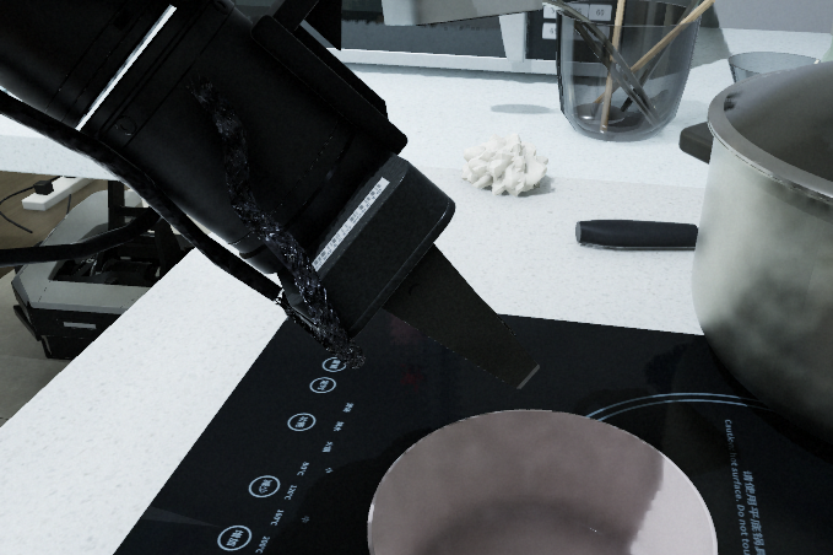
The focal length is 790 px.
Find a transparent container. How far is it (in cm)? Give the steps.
Location: (629, 70)
Edge pixels: (556, 70), (690, 70)
Size in pixels = 690 - 556 = 134 px
Real size ≈ 12.1 cm
Distance = focal length × real size / size in pixels = 790 × 12.1 / 134 = 71.3 cm
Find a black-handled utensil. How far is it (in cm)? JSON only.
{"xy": [686, 232], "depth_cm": 55.2}
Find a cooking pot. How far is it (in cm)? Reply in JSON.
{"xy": [784, 285], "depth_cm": 33.8}
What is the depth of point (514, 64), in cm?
91.7
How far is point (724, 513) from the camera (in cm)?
33.7
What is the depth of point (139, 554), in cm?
31.5
